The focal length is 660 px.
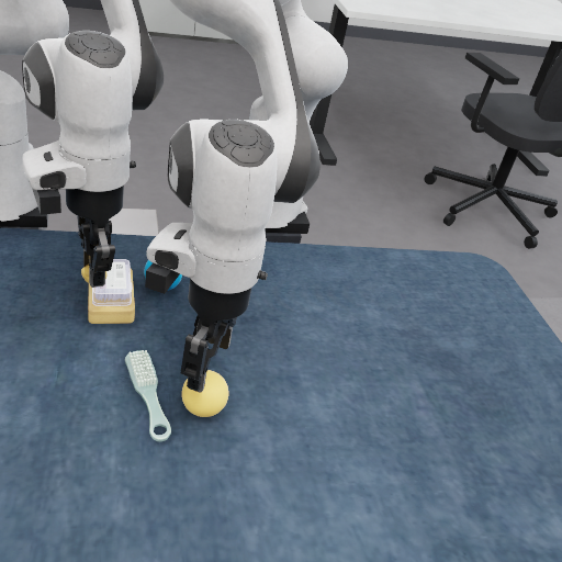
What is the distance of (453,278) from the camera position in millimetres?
1303

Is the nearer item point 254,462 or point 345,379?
point 254,462

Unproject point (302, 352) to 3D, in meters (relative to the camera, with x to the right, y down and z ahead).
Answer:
(0.034, 0.116, 1.063)

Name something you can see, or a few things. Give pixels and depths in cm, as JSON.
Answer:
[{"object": "yellow sponge", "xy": [101, 311], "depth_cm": 102.0}]

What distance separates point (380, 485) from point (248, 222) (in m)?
0.42

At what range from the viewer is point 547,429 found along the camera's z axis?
102.1 cm

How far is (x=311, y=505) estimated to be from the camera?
844 mm

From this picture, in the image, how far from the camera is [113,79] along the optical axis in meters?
0.77

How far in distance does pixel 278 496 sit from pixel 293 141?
446 mm

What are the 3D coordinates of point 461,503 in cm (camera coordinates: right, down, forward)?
(24.2, 29.8, 88.6)

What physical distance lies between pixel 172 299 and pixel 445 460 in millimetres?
503

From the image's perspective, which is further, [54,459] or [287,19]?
[287,19]

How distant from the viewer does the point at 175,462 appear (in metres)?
0.86

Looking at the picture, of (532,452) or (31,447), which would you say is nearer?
(31,447)

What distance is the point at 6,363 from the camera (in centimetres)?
94.2

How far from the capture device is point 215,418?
928 millimetres

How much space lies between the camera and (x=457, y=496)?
2.931ft

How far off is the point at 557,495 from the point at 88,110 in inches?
31.62
